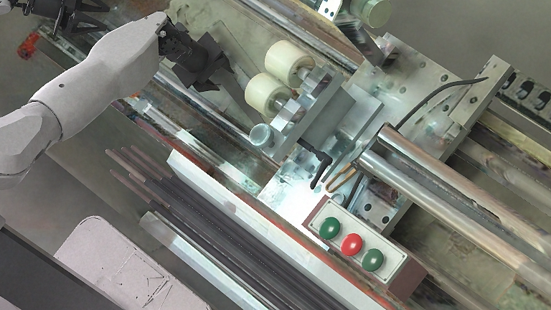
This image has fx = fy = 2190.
Q: Camera distance of point 177,212 (feet)?
A: Point 177,212 sits about 13.8 feet away.
Q: The dark rod near 243,258 and the long tray near 354,298: distance (feet)?
A: The distance is about 1.0 feet.
Q: How long would a straight line from the metal roller carriage near 379,114 to the dark rods near 314,288 be (feet)?
A: I get 1.2 feet.
Q: need distance point 56,18 to point 89,283
Use feet.
A: They're about 2.1 feet apart.
